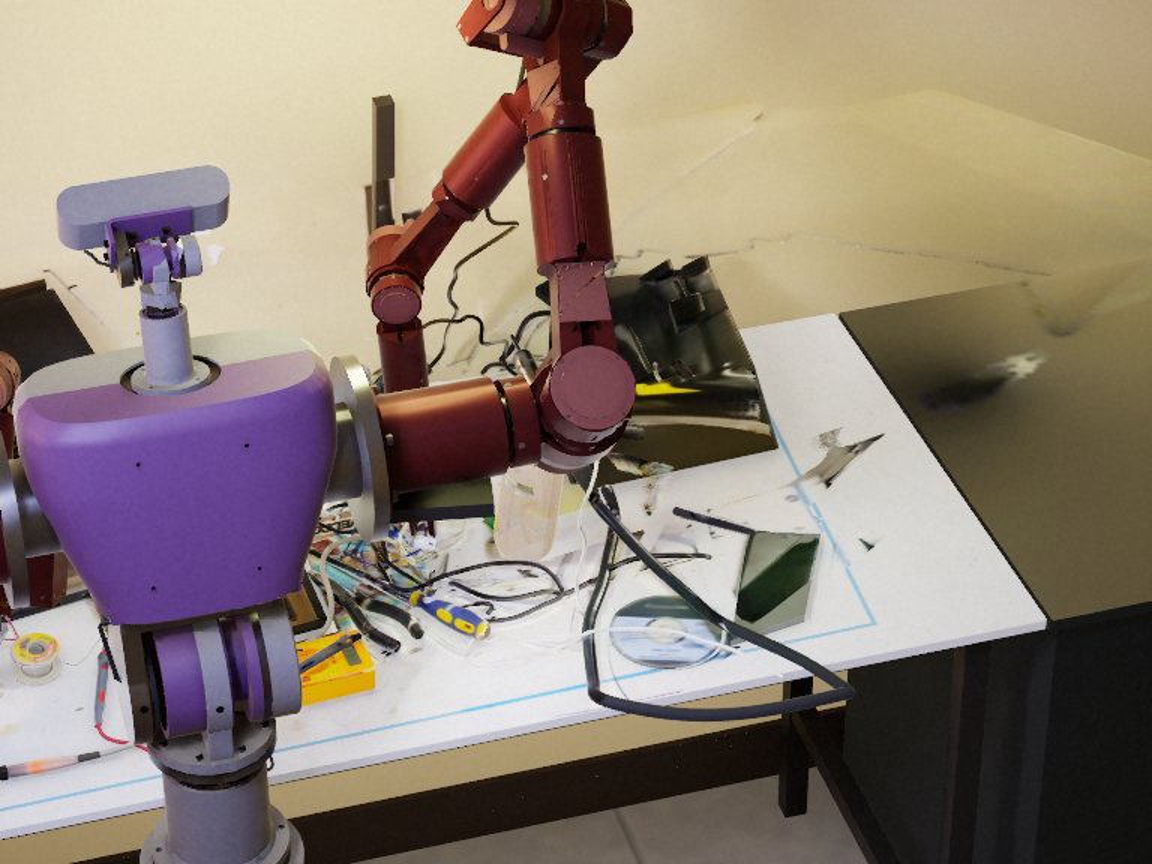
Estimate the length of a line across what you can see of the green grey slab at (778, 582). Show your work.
Physical size ≈ 7.7 cm
Endpoints: (741, 576), (811, 588)
Apparent size = √((811 - 741)² + (588 - 576)²) = 71 px
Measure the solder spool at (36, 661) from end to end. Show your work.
Physical size ≈ 5.6 cm
Endpoints: (33, 633), (39, 685)
Apparent size = √((39 - 33)² + (685 - 633)²) = 52 px
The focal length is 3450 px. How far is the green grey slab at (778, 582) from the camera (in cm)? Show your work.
Distance from the camera = focal length · physical size / apparent size = 3450 · 7.7 / 71 = 374.2 cm
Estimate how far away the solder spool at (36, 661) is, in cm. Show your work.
Distance from the camera = focal length · physical size / apparent size = 3450 · 5.6 / 52 = 371.5 cm
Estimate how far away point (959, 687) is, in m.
3.71
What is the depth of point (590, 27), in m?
3.26
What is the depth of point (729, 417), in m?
3.82
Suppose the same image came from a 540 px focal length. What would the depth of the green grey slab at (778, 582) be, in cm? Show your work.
Distance from the camera = focal length · physical size / apparent size = 540 · 7.7 / 71 = 58.6 cm
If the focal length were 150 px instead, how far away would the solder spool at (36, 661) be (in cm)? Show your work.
Distance from the camera = focal length · physical size / apparent size = 150 · 5.6 / 52 = 16.2 cm
